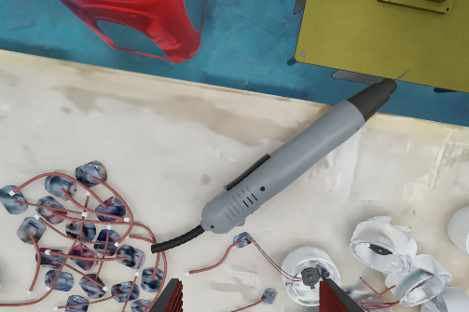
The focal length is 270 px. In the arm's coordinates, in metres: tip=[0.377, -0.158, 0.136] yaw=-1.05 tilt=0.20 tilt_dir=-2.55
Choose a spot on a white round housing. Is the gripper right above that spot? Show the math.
White round housing: at (388, 241)
Spot straight below the gripper: (241, 223)
Gap right in the image ~ 0.125 m
Gap up in the image ~ 0.005 m, after correcting for the viewing angle (in raw pixels, the point is below the landing spot)
Image right, in the arm's axes = (cos(yaw), sin(yaw)) = (cos(-1.05), sin(-1.05)) = (0.498, -0.867)
Image up, in the arm's axes = (-sin(yaw), cos(yaw)) = (0.867, 0.498)
Move = gap right * image right + gap up * image up = 0.125 * (0.498, -0.867) + 0.005 * (0.867, 0.498) = (0.067, -0.106) m
New position = tip + move = (0.377, -0.158) + (0.067, -0.106) = (0.444, -0.264) m
Distance to move = sqrt(0.067**2 + (-0.106)**2) = 0.125 m
Lined up (within 0.02 m)? 0.125 >= 0.02, so no
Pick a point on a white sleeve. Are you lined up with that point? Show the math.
White sleeve: at (460, 225)
Spot straight below the gripper: (241, 223)
Gap right in the image ~ 0.214 m
Gap up in the image ~ 0.005 m
Image right, in the arm's axes = (cos(yaw), sin(yaw)) = (cos(-1.05), sin(-1.05)) = (0.498, -0.867)
Image up, in the arm's axes = (-sin(yaw), cos(yaw)) = (0.867, 0.498)
Move = gap right * image right + gap up * image up = 0.214 * (0.498, -0.867) + 0.005 * (0.867, 0.498) = (0.111, -0.183) m
New position = tip + move = (0.377, -0.158) + (0.111, -0.183) = (0.488, -0.341) m
Distance to move = sqrt(0.111**2 + (-0.183)**2) = 0.214 m
Lined up (within 0.02 m)? 0.214 >= 0.02, so no
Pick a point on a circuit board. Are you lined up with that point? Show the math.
Circuit board: at (89, 172)
Spot straight below the gripper: (241, 223)
Gap right in the image ~ -0.149 m
Gap up in the image ~ 0.056 m
Image right, in the arm's axes = (cos(yaw), sin(yaw)) = (cos(-1.05), sin(-1.05)) = (0.498, -0.867)
Image up, in the arm's axes = (-sin(yaw), cos(yaw)) = (0.867, 0.498)
Move = gap right * image right + gap up * image up = -0.149 * (0.498, -0.867) + 0.056 * (0.867, 0.498) = (-0.026, 0.157) m
New position = tip + move = (0.377, -0.158) + (-0.026, 0.157) = (0.351, -0.001) m
Distance to move = sqrt((-0.026)**2 + 0.157**2) = 0.159 m
Lined up (within 0.02 m)? 0.159 >= 0.02, so no
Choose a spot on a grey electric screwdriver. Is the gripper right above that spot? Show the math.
Grey electric screwdriver: at (312, 145)
Spot straight below the gripper: (241, 223)
Gap right in the image ~ 0.057 m
Gap up in the image ~ 0.086 m
Image right, in the arm's axes = (cos(yaw), sin(yaw)) = (cos(-1.05), sin(-1.05)) = (0.498, -0.867)
Image up, in the arm's axes = (-sin(yaw), cos(yaw)) = (0.867, 0.498)
Move = gap right * image right + gap up * image up = 0.057 * (0.498, -0.867) + 0.086 * (0.867, 0.498) = (0.103, -0.007) m
New position = tip + move = (0.377, -0.158) + (0.103, -0.007) = (0.480, -0.165) m
Distance to move = sqrt(0.103**2 + (-0.007)**2) = 0.103 m
Lined up (within 0.02 m)? 0.103 >= 0.02, so no
